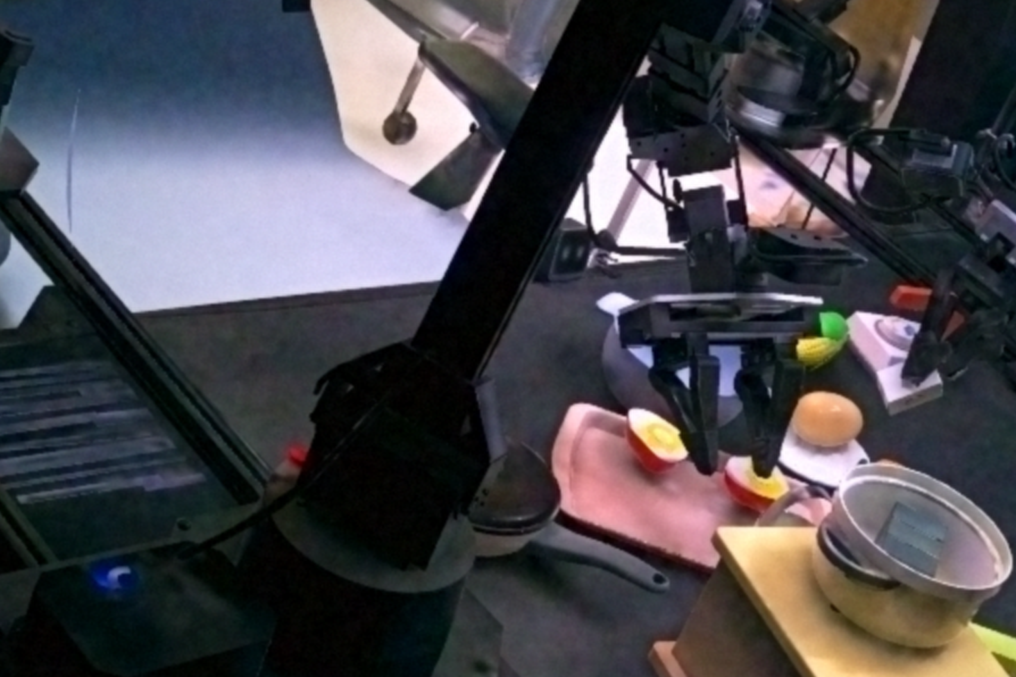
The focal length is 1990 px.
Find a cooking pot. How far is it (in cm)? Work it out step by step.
Pixel: (907, 597)
Edge pixels: (825, 517), (987, 598)
Apparent span = √((987 - 825)² + (598 - 517)²) = 181 px
Real span ≈ 10.7 cm
Distance = focal length × real span / apparent span = 1990 × 10.7 / 181 = 117.6 cm
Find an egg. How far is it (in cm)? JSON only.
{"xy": [831, 411], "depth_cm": 155.9}
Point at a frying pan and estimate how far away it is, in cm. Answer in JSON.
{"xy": [561, 542], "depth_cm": 129.4}
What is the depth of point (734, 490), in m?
1.44
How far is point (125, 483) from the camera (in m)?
1.22
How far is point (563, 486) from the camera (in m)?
1.38
